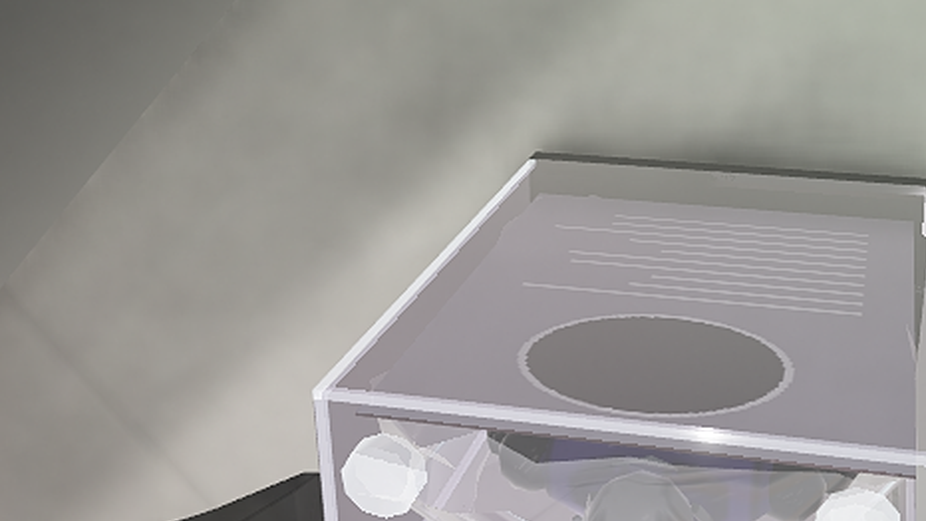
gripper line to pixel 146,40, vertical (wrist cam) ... 67 millimeters up
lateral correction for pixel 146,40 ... left
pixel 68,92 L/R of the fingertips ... left
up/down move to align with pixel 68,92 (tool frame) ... 62 millimeters up
